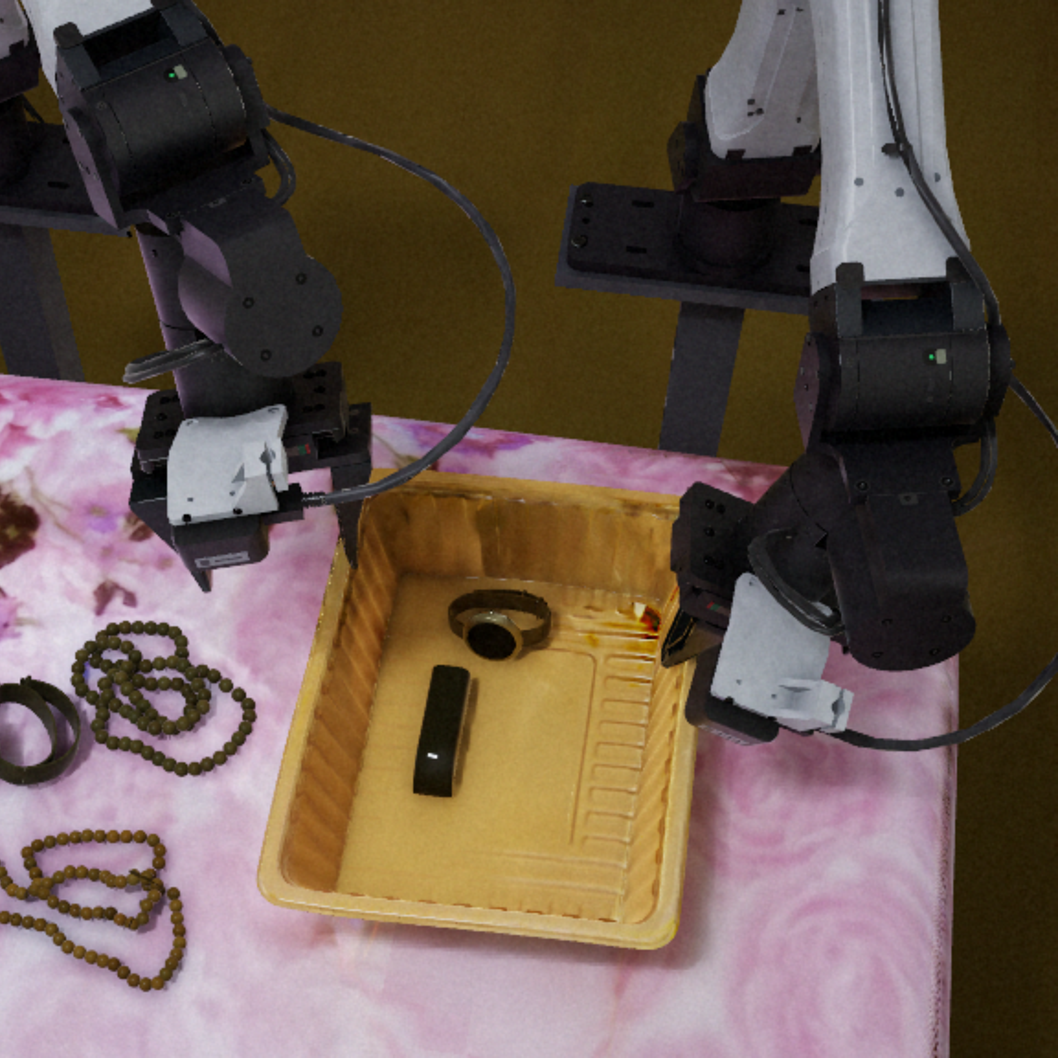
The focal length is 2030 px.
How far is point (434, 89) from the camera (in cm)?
225.5
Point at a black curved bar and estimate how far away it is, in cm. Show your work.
Location: (434, 728)
Edge pixels: (430, 795), (452, 666)
Size in pixels = √((452 - 430)² + (795 - 666)²) = 131 px
Physical size ≈ 7.4 cm
Depth = focal length · physical size / size in pixels = 2030 · 7.4 / 131 = 114.7 cm
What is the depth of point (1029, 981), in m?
1.632
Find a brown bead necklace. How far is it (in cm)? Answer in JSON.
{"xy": [109, 880], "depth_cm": 110.6}
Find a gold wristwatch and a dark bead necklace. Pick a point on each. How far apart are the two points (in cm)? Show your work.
Gold wristwatch: pixel (491, 630), depth ≈ 115.1 cm
Dark bead necklace: pixel (123, 680), depth ≈ 117.3 cm
Gap across the image ≈ 21.3 cm
Depth gap = 117.3 - 115.1 = 2.2 cm
Straight-line distance = √(gap across the image² + depth gap²) = √(21.3² + 2.2²) = 21.4 cm
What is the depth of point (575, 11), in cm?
232.9
